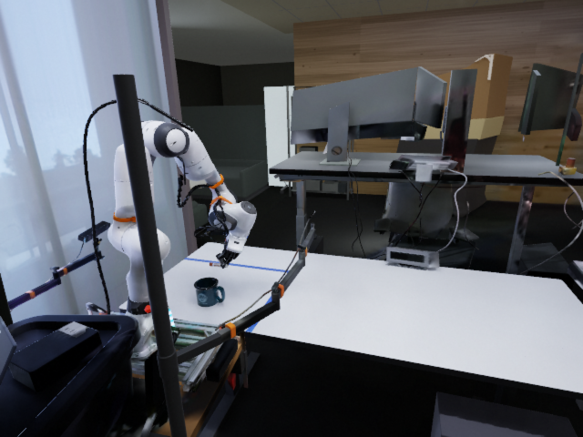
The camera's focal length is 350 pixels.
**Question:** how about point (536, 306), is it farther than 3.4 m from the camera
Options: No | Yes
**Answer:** No

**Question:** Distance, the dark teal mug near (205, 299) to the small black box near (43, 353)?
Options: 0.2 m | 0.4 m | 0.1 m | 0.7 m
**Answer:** 0.7 m

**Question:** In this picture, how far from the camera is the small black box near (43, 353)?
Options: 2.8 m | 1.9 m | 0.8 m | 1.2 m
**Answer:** 0.8 m

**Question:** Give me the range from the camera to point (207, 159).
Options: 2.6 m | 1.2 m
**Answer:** 1.2 m

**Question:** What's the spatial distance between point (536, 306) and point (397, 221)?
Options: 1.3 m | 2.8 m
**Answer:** 1.3 m

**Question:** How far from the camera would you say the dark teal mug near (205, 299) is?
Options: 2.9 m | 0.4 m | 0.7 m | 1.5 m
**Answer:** 1.5 m

